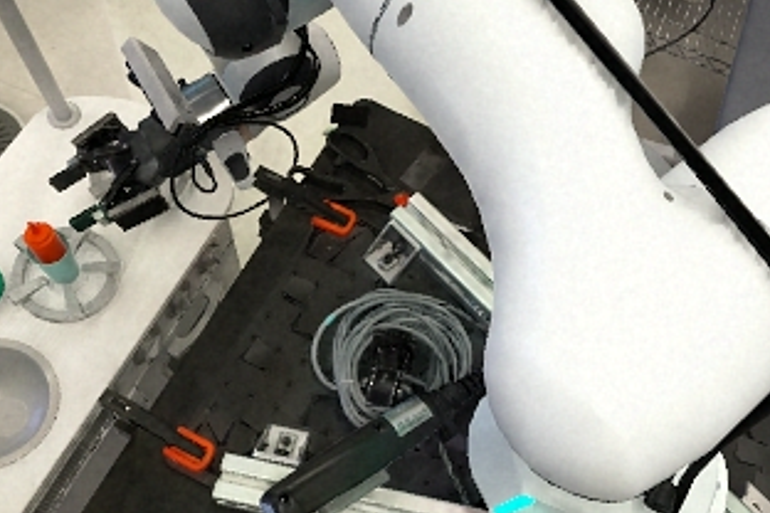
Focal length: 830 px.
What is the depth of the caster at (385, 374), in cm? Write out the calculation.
Physical size ≈ 6.8 cm
Edge pixels: (378, 406), (396, 333)
Apparent size = √((396 − 378)² + (406 − 333)²) = 75 px
Distance = focal length × physical size / apparent size = 830 × 6.8 / 75 = 75.3 cm
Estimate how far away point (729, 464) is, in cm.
78.5
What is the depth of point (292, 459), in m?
0.698
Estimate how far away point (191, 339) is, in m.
1.166
